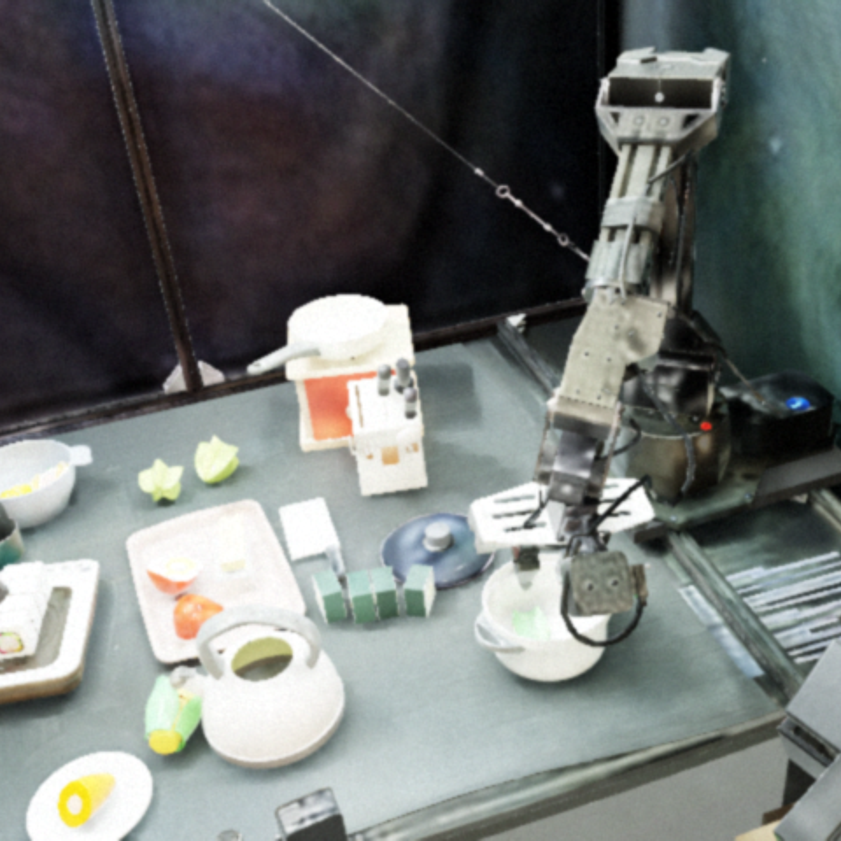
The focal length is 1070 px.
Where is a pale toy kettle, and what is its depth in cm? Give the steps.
Pixel: (274, 671)
Edge pixels: (215, 615), (309, 754)
Apparent size = √((309 - 215)² + (754 - 615)²) = 168 px
Physical size ≈ 14.4 cm
Distance from the camera = focal length · physical size / apparent size = 1070 · 14.4 / 168 = 91.7 cm
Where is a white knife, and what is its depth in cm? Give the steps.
Pixel: (303, 521)
Edge pixels: (289, 550), (337, 537)
Apparent size = √((337 - 289)² + (550 - 537)²) = 50 px
Physical size ≈ 5.3 cm
Distance from the camera = focal length · physical size / apparent size = 1070 · 5.3 / 50 = 113.4 cm
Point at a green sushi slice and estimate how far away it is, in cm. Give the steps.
Pixel: (332, 598)
Edge pixels: (323, 571), (336, 621)
Apparent size = √((336 - 323)² + (621 - 571)²) = 52 px
Physical size ≈ 5.0 cm
Distance from the camera = focal length · physical size / apparent size = 1070 · 5.0 / 52 = 102.9 cm
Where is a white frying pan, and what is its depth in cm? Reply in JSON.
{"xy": [318, 339], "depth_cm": 129.8}
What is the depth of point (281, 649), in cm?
98.8
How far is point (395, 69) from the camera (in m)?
1.306
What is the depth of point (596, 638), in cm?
94.8
